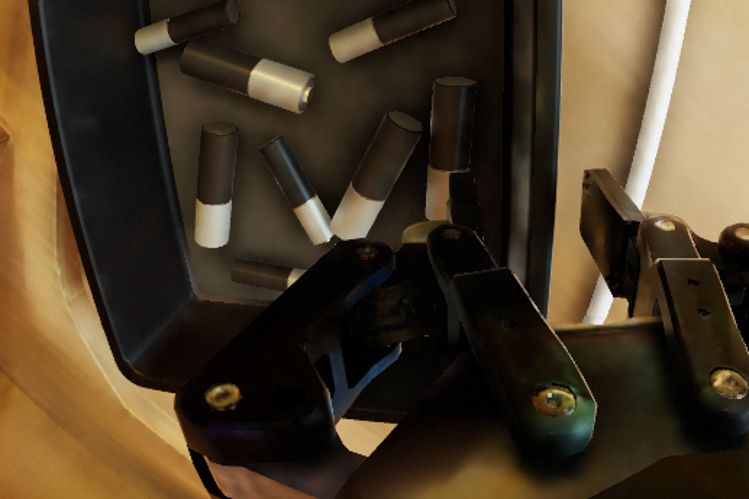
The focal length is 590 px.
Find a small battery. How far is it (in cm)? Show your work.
Position in the image: (297, 193)
Edges: (269, 140), (327, 241)
Size in the image = sqrt((327 - 269)^2 + (241 - 140)^2) = 116 px
Physical size ≈ 4.3 cm
Depth = focal length * physical size / size in the image = 590 * 4.3 / 116 = 21.9 cm
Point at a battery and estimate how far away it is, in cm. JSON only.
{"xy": [213, 189], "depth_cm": 21.6}
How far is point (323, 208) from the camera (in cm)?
22.2
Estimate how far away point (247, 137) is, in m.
0.220
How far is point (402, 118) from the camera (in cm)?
20.2
